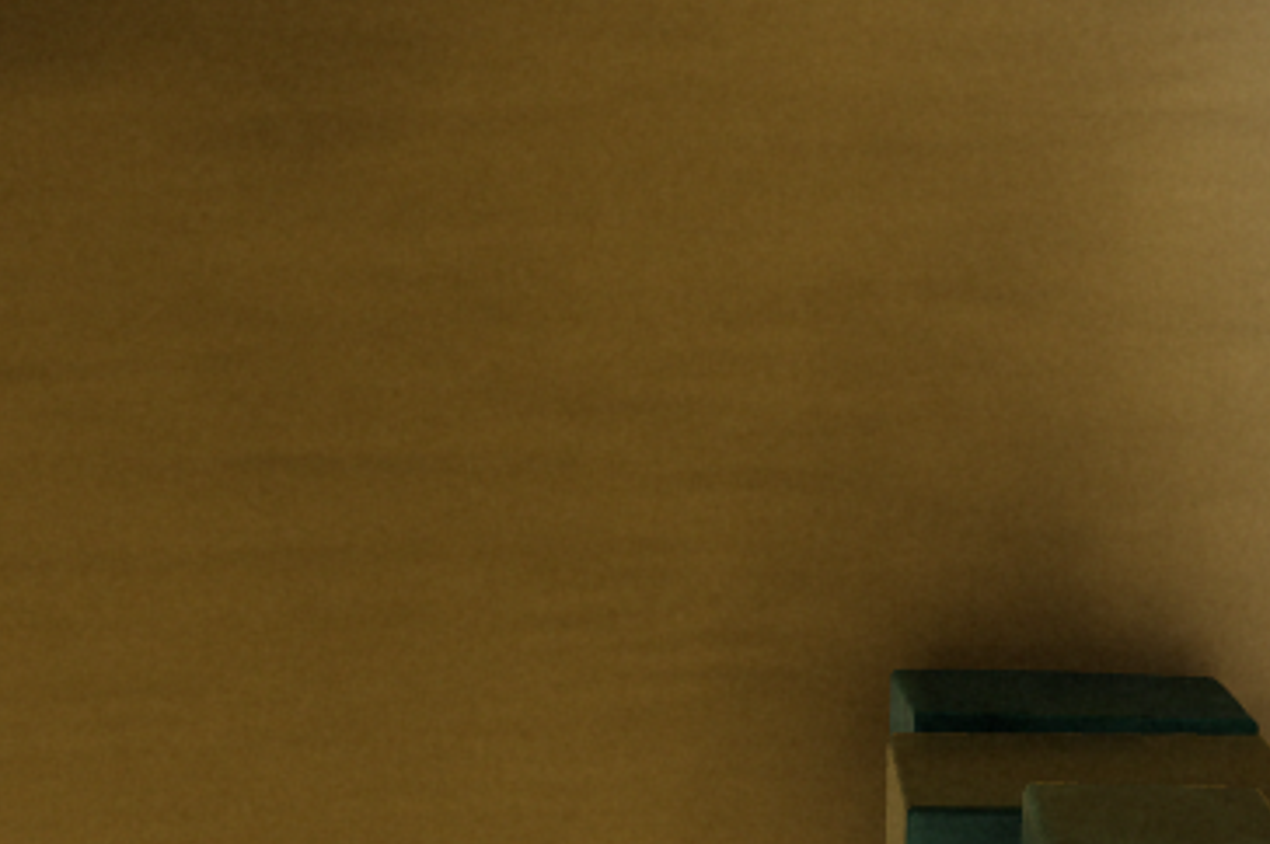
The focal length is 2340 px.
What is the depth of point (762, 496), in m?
0.25
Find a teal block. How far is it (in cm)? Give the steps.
Position in the image: (1208, 702)
Endpoints: (890, 702), (1238, 702)
Size in the image = 1238 − 890 = 348 px
True size ≈ 3.5 cm
Distance from the camera = focal length × true size / size in the image = 2340 × 3.5 / 348 = 23.5 cm
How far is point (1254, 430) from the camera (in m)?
0.25
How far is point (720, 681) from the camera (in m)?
0.25
